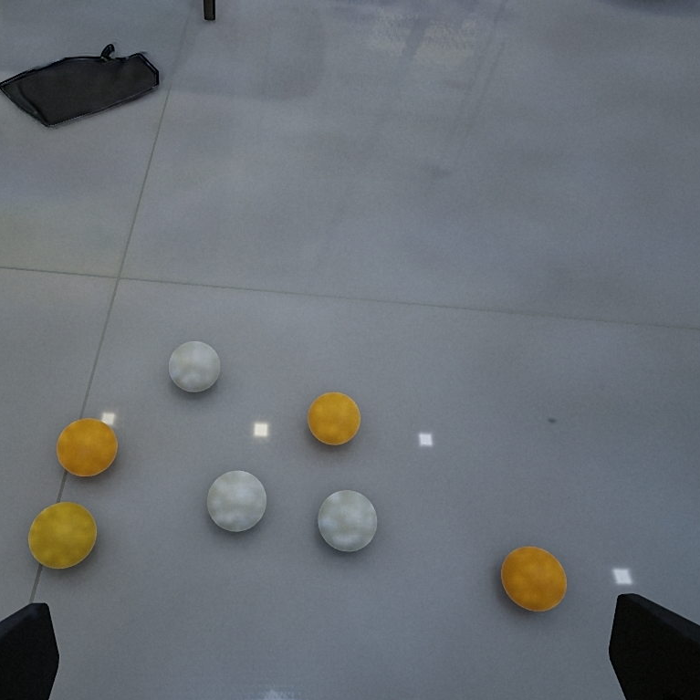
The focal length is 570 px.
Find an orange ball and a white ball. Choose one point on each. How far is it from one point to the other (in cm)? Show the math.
Orange ball: at (93, 454), depth ≈ 38.5 cm
White ball: at (345, 522), depth ≈ 37.3 cm
Difference across the image ≈ 17.5 cm
Depth difference = 38.5 − 37.3 = 1.2 cm
Total distance = √(difference across the image² + depth difference²) = √(17.5² + 1.2²) = 17.5 cm
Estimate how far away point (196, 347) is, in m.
0.442
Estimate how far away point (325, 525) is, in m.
0.380
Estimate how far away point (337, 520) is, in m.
0.374
